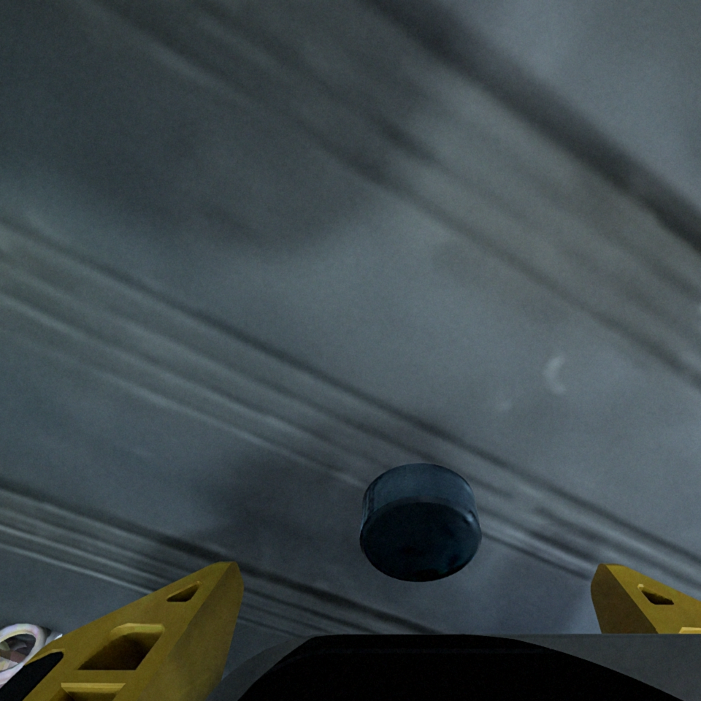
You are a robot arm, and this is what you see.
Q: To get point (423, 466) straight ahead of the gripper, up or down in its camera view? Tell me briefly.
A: Direction: up.
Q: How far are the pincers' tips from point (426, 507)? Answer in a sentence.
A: The gap is 17 millimetres.
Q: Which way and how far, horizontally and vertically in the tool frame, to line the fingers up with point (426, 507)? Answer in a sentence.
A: In the end effector's frame, pointing the fingers straight at point (426, 507) calls for a shift of 3 millimetres to the right and 11 millimetres up.
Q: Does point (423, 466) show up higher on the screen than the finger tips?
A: Yes.
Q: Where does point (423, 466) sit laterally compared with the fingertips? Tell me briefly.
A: 3 millimetres to the right to line up with point (423, 466).
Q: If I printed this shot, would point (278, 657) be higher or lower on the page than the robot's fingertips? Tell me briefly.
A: Point (278, 657) is lower in the shot.
